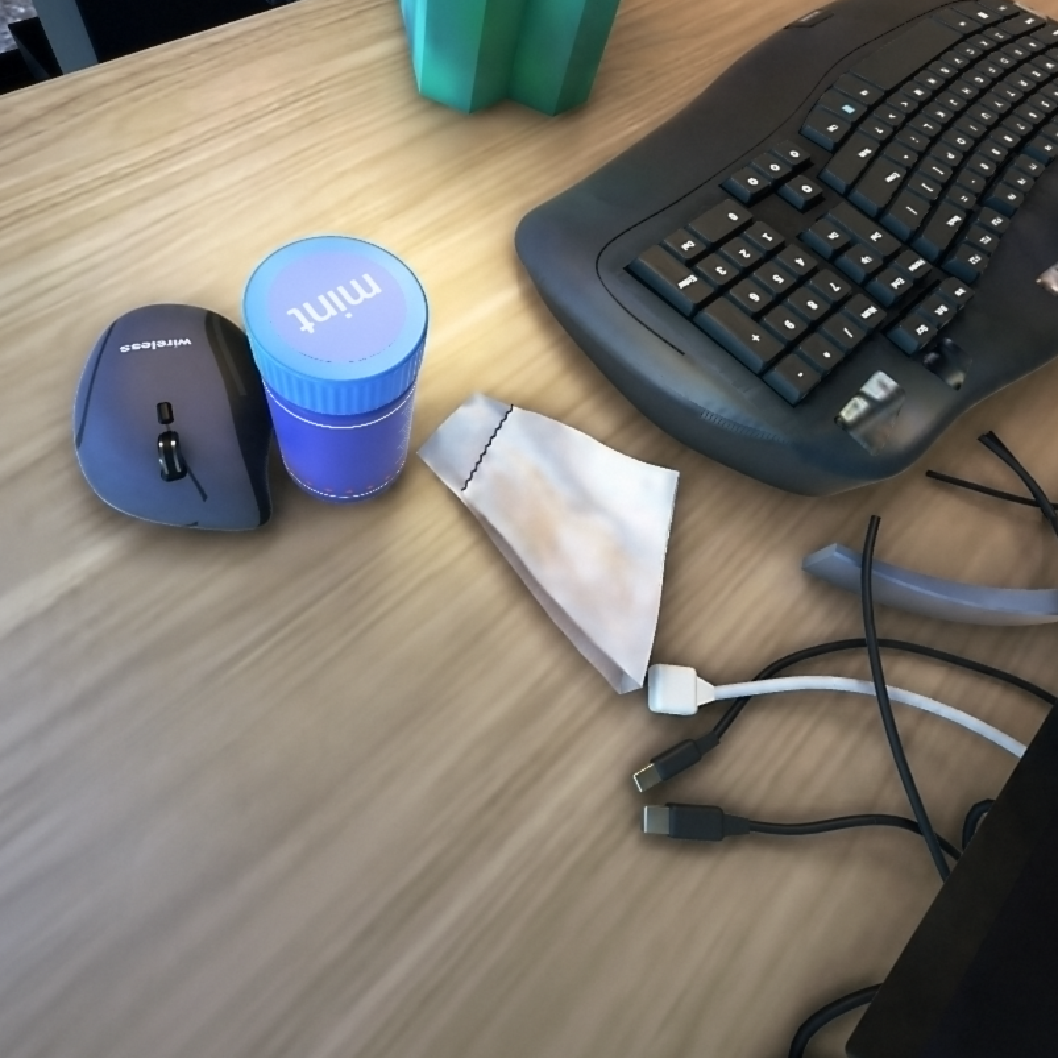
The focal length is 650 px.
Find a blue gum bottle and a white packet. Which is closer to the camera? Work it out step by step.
Blue gum bottle: at (330, 297), depth: about 19.1 cm
White packet: at (600, 551), depth: about 26.8 cm
Comparison: 19.1 < 26.8
Closer to the camera: blue gum bottle
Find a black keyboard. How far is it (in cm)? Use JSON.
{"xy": [891, 260], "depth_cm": 32.7}
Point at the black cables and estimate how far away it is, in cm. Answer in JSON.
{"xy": [800, 1044], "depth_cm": 22.0}
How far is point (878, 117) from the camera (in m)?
0.38
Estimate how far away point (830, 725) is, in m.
0.27
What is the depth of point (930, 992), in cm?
13.7
